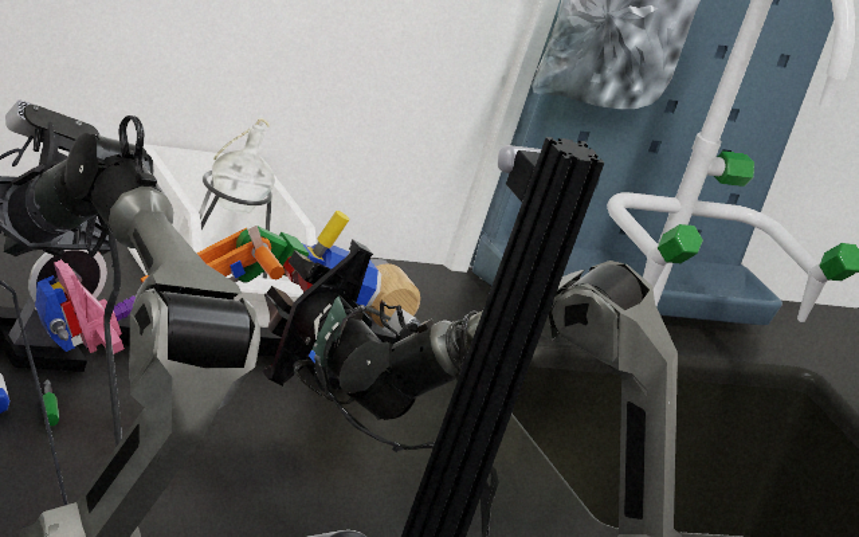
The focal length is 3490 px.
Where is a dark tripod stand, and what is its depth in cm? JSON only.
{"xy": [267, 223], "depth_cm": 390.3}
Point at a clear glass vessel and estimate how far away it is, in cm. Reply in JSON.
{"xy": [248, 173], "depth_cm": 385.6}
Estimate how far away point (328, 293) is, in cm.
349.8
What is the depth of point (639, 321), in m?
3.249
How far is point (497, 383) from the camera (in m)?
3.036
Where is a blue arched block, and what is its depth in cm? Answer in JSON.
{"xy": [44, 291], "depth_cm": 355.2}
